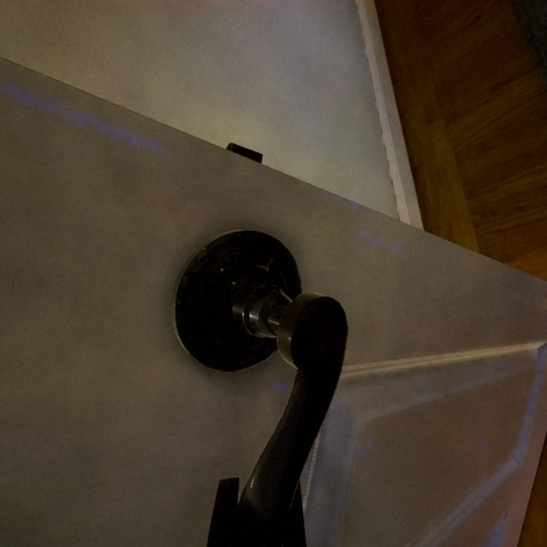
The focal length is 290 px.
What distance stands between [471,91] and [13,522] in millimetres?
1274

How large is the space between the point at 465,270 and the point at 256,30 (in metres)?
0.779

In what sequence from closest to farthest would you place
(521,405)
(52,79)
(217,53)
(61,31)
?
(52,79) → (61,31) → (521,405) → (217,53)

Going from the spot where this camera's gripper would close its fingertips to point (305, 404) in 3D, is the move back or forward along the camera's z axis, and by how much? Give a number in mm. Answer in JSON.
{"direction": "back", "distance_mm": 17}

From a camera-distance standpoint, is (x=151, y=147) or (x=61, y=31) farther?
(x=61, y=31)

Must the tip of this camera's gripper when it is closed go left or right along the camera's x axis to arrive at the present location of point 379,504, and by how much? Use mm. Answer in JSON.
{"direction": "right", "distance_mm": 97}

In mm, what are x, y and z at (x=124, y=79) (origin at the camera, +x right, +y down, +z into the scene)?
(-240, -313, 461)

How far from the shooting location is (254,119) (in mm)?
623

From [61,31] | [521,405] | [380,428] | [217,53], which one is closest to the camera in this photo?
[380,428]

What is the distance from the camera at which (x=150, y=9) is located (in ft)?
1.735

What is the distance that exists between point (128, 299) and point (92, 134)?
56 mm

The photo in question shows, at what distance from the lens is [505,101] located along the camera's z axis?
2.739ft

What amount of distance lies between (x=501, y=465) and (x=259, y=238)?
0.682m

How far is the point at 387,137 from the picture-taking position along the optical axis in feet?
3.299

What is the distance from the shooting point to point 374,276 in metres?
0.192

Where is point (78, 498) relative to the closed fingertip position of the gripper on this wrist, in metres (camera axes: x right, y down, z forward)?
(-0.068, -0.004, -0.004)

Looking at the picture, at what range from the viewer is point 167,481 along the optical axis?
0.416ft

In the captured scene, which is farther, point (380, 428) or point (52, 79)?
point (380, 428)

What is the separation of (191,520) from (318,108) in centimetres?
88.9

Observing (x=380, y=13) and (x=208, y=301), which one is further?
(x=380, y=13)

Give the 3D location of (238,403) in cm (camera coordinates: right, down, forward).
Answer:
(-1.7, 6.5, 14.3)

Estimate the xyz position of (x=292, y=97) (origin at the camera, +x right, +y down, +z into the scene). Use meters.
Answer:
(0.049, -0.452, 0.733)

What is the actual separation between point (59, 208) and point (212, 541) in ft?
0.372

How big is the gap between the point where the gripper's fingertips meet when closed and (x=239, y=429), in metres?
0.038

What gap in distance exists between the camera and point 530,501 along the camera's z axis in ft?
2.305

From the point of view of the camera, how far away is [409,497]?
0.920 feet

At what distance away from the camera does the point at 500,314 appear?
352 millimetres
